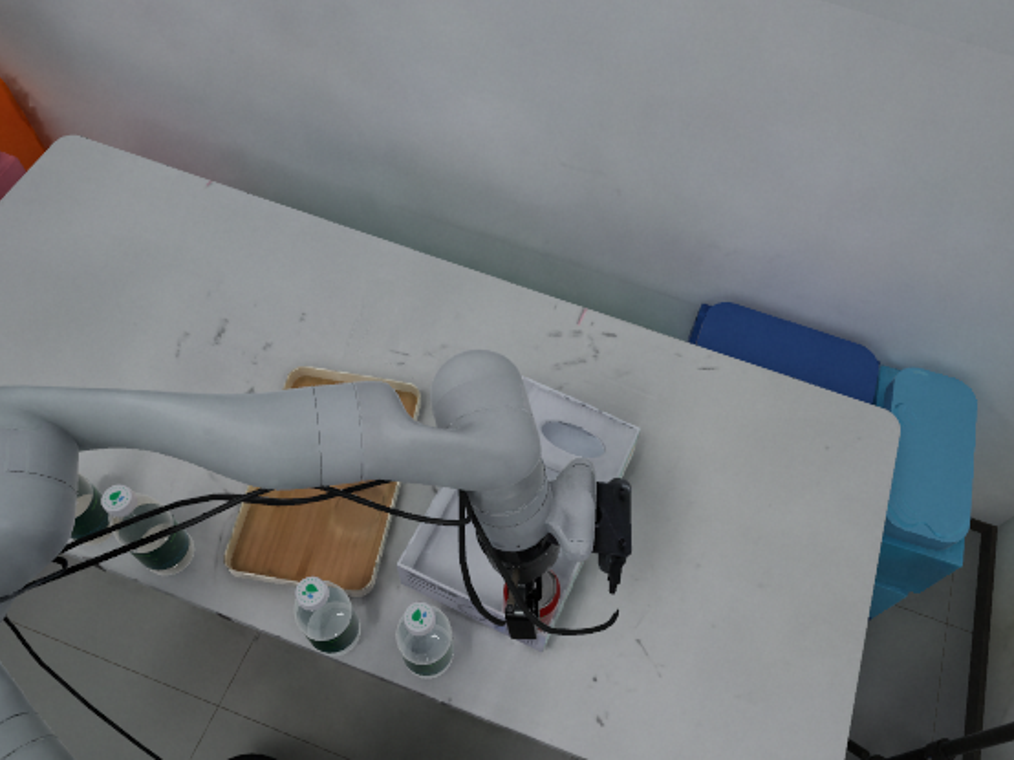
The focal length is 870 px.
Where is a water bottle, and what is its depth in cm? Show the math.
Location: (438, 654)
Opposite edges: (399, 650), (451, 637)
Apparent size = √((451 − 399)² + (650 − 637)²) = 54 px
Actual size ≈ 5.7 cm
Depth = focal length × actual size / apparent size = 870 × 5.7 / 54 = 91.8 cm
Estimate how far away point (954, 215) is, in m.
1.13
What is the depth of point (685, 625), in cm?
110.0
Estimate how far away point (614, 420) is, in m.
1.15
